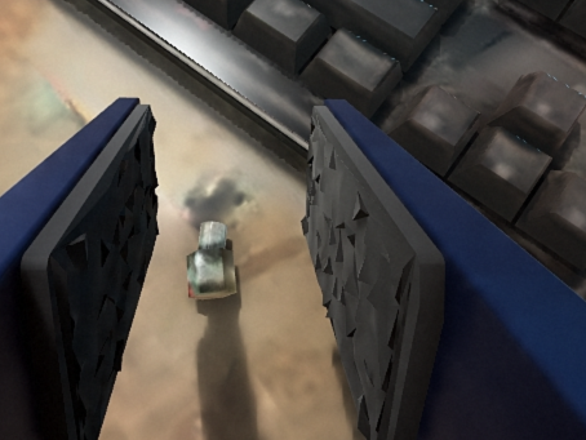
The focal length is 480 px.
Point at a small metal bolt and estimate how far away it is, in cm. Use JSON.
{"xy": [211, 278], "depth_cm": 11.9}
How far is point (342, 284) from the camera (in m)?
0.061
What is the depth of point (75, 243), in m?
0.041
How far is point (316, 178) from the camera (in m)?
0.075
